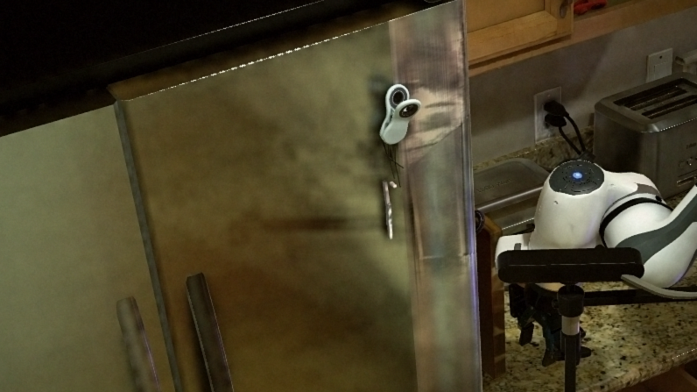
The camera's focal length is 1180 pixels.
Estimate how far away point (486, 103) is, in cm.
250.2
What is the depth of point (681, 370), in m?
2.170
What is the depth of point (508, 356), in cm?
215.1
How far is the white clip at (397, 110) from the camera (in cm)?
144.7
